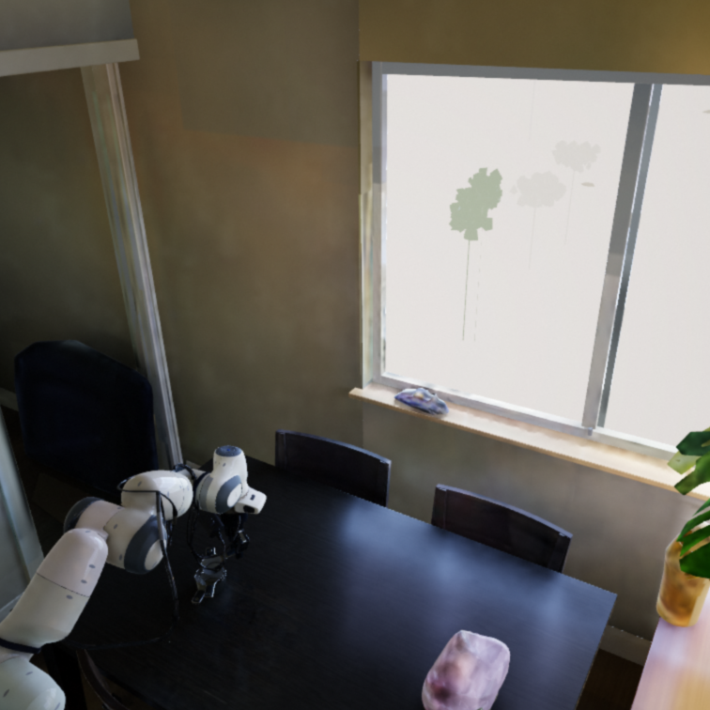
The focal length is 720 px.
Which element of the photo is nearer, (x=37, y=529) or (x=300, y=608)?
(x=300, y=608)

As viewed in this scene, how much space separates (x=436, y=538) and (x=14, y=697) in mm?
1289

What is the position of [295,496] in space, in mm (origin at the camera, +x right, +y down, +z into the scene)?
(-200, 472, 2400)

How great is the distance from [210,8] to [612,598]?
90.81 inches

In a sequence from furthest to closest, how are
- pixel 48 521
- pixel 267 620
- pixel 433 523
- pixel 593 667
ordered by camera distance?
1. pixel 48 521
2. pixel 593 667
3. pixel 433 523
4. pixel 267 620

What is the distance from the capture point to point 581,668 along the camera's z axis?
70.33 inches

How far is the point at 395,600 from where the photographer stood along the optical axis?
1989 mm

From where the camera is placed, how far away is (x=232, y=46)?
2.531 m

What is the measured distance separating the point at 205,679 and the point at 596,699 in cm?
152.6

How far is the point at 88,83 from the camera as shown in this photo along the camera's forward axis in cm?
286.7

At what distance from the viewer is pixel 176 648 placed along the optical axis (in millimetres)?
1854

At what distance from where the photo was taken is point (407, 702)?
5.604ft

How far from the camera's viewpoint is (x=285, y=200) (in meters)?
2.683

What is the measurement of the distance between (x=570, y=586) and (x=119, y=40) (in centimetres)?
243.8

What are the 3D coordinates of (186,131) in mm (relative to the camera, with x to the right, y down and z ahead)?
(-658, -870, 2798)

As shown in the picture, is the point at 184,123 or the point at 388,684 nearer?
the point at 388,684

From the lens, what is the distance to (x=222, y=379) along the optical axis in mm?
3282
